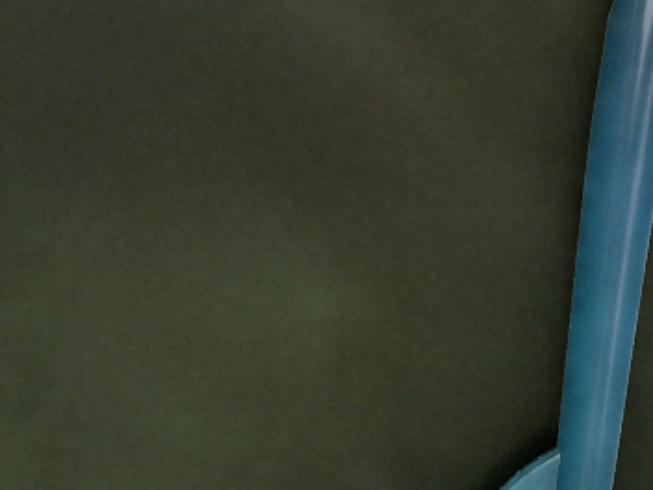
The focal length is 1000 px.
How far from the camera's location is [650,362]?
12.3 centimetres

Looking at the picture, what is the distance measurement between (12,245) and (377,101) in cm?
4.2

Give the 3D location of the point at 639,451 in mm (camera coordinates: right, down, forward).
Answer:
(40, 27, 131)

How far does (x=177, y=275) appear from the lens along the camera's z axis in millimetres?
112

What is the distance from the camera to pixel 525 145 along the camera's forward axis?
0.106 metres

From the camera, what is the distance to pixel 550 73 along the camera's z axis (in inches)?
3.99

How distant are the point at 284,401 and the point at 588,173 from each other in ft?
0.152

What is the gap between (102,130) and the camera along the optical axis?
101 mm

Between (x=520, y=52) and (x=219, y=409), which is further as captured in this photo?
(x=219, y=409)

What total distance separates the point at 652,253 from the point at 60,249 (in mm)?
66

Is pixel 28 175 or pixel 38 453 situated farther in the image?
pixel 38 453

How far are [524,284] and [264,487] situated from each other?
43mm

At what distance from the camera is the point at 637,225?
0.101 meters

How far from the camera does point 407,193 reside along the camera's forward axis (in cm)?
10.8

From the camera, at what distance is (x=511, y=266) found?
0.374 ft

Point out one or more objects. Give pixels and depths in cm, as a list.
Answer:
- blue feather quill pen [613, 219]: 10.1 cm

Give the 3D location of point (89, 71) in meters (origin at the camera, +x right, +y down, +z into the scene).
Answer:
(-0.023, -0.017, 0.098)

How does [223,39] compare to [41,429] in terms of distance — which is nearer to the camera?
[223,39]
